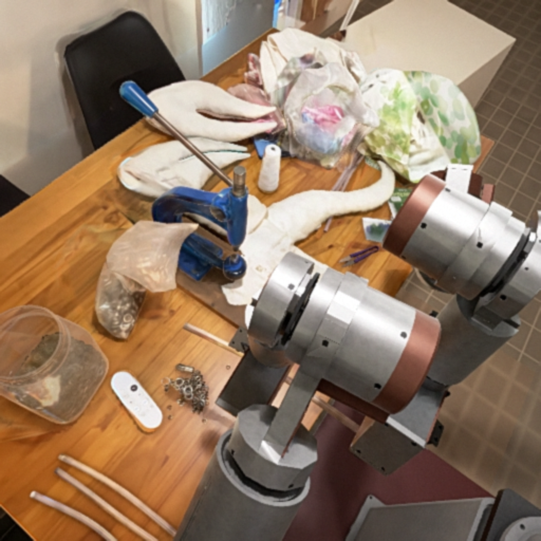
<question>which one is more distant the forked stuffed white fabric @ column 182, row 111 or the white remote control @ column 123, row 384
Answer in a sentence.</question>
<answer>It would be the forked stuffed white fabric.</answer>
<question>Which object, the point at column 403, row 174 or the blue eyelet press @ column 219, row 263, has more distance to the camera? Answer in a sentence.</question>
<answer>That's the point at column 403, row 174.</answer>
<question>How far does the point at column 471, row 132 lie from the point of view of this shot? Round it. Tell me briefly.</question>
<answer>Maybe 113 centimeters.</answer>
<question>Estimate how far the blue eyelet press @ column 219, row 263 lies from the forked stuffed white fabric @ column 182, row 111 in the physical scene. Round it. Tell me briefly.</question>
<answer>Around 44 centimeters, point to point.</answer>
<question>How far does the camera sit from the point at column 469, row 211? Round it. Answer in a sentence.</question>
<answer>That's 29 centimeters.</answer>
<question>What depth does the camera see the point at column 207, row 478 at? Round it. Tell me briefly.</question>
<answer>Somewhere near 30 centimeters.</answer>
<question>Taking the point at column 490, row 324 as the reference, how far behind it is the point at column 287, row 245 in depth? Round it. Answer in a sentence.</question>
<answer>It's 59 centimeters farther away.</answer>
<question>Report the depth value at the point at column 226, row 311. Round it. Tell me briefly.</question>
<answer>Roughly 83 centimeters.</answer>
